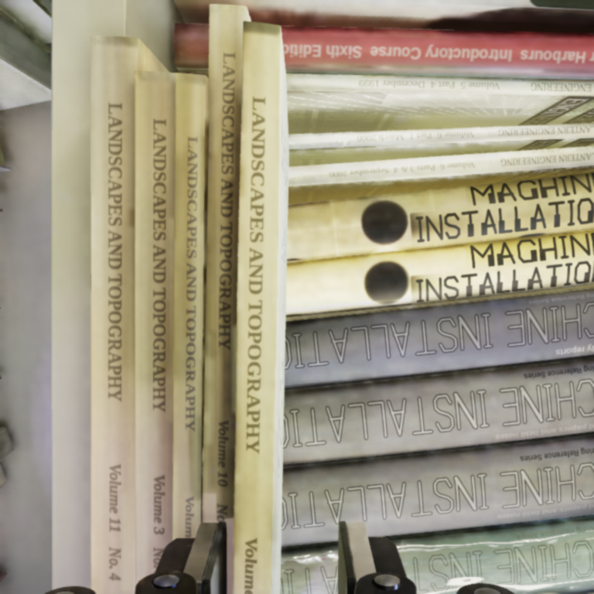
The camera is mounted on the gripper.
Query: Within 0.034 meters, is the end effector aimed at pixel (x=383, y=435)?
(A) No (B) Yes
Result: A
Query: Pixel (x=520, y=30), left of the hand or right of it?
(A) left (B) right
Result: B
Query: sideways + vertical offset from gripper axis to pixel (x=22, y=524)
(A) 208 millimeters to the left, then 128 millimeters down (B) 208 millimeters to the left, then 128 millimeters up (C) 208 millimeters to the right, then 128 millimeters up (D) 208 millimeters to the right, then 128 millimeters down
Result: A
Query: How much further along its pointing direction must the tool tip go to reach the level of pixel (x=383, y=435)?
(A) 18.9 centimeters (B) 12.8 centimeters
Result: A
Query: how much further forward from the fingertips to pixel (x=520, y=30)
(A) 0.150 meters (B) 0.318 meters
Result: A
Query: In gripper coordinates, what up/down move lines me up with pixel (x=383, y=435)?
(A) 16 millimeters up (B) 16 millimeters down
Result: B
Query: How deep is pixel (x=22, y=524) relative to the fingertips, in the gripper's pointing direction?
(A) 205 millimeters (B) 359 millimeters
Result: B
